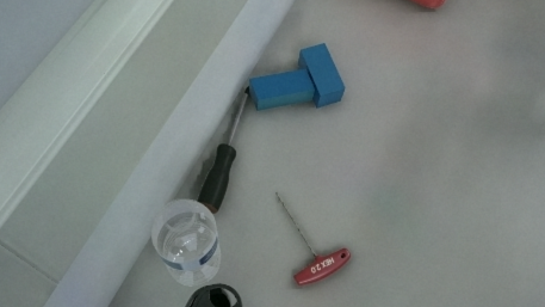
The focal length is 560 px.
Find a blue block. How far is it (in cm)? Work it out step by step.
Location: (324, 83)
Opposite edges: (309, 46), (333, 103)
Apparent size = √((333 − 309)² + (103 − 46)²) = 62 px
Physical size ≈ 9.0 cm
Depth = focal length × physical size ÷ apparent size = 560 × 9.0 ÷ 62 = 81.3 cm
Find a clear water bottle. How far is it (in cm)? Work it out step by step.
Location: (184, 259)
Opposite edges: (157, 252), (218, 235)
Apparent size = √((218 − 157)² + (252 − 235)²) = 63 px
Physical size ≈ 6.1 cm
Depth = focal length × physical size ÷ apparent size = 560 × 6.1 ÷ 63 = 54.2 cm
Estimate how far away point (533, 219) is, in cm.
80.3
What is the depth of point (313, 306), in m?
0.696
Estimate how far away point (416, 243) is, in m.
0.757
